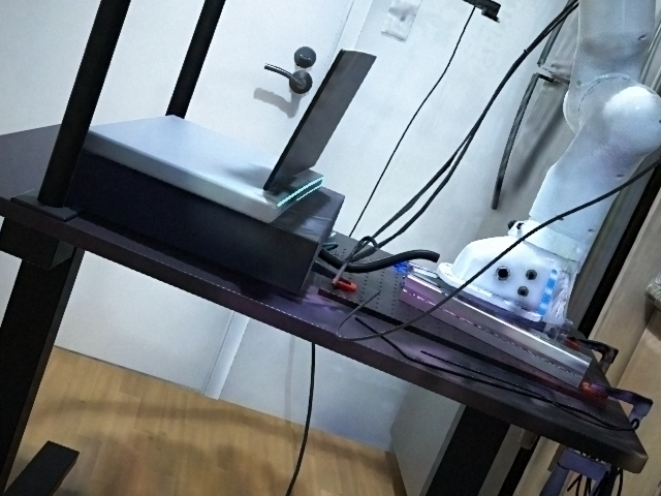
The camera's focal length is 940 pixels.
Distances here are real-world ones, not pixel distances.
Question: how far is it pixel [186, 364] to pixel [540, 60]
Reply in plain English.
Answer: Best guess: 1.34 m.

Question: What's the depth of pixel [186, 364] in this frame? Reply in plain English.
Answer: 2.83 m.

Question: What's the distance from my viewpoint to pixel [558, 177]? Reply in plain English.
Answer: It's about 1.44 m away.

Question: Does pixel [578, 376] appear deeper in the image than pixel [540, 60]?
Answer: no

Question: How far do you reckon pixel [175, 378] is from pixel [295, 84]? Reply in plain English.
Answer: Around 0.95 m.

Question: Tell me the distance from the viewpoint to pixel [175, 378]. Reply in plain English.
Answer: Maybe 2.84 m.

